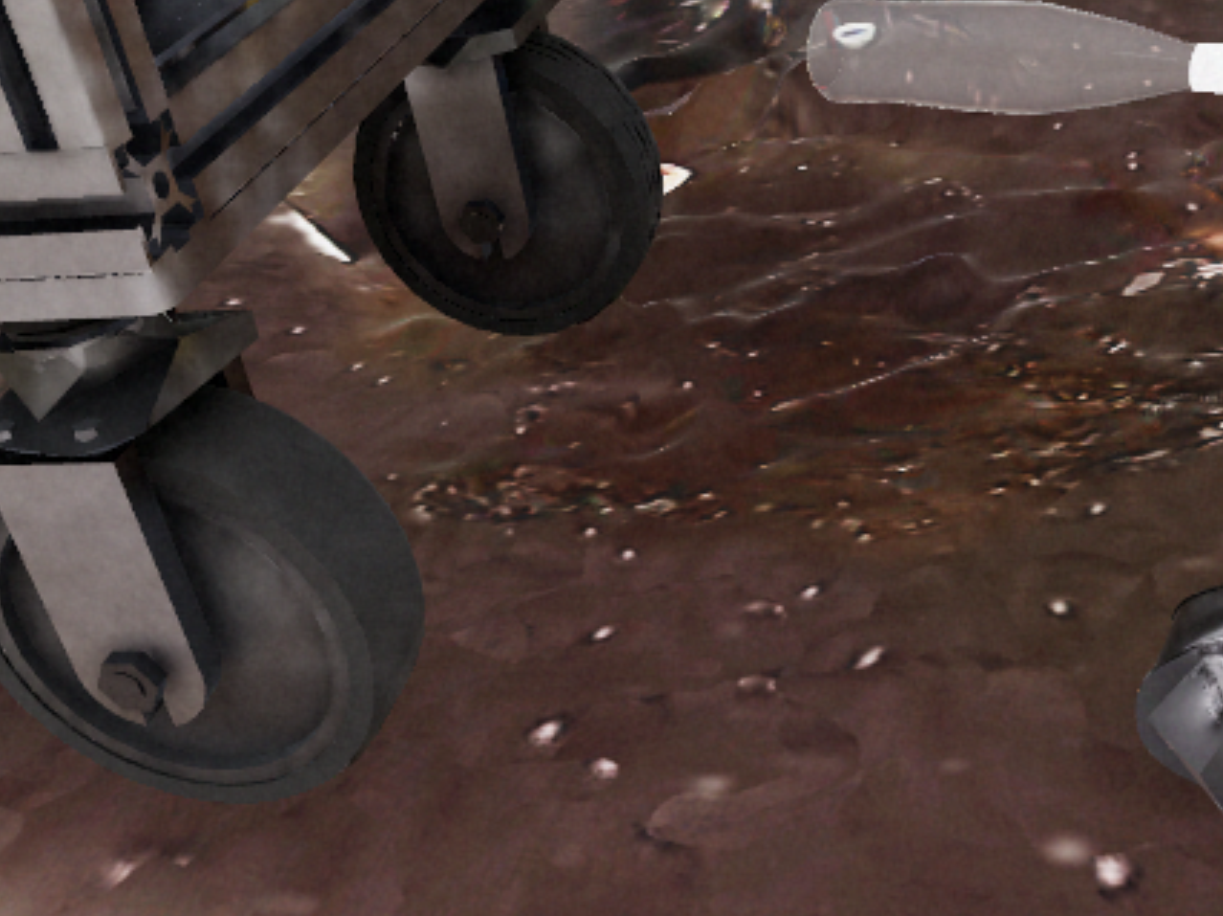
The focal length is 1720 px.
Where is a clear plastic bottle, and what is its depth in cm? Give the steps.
Position in the image: (856, 53)
Opposite edges: (807, 44), (1191, 68)
Span in pixels = √((1191 - 807)² + (68 - 44)²) = 385 px
Real span ≈ 24.3 cm
Distance from the camera = focal length · real span / span in pixels = 1720 · 24.3 / 385 = 108.6 cm
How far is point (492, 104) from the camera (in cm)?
77.5
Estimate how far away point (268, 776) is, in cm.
58.3
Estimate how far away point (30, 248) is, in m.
0.387
